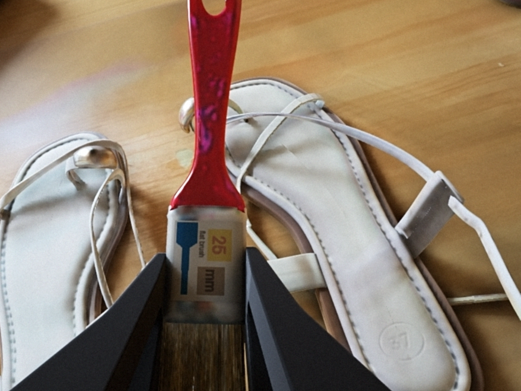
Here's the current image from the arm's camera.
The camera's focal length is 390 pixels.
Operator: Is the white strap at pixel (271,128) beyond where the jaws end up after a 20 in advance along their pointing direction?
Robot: No.
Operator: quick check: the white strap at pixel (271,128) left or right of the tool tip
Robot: Horizontally, the white strap at pixel (271,128) is offset from the gripper to the right.
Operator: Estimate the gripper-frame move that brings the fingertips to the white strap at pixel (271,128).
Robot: In the end effector's own frame, reaching the white strap at pixel (271,128) takes a move of 1.5 in right, 1.2 in down and 6.4 in forward.
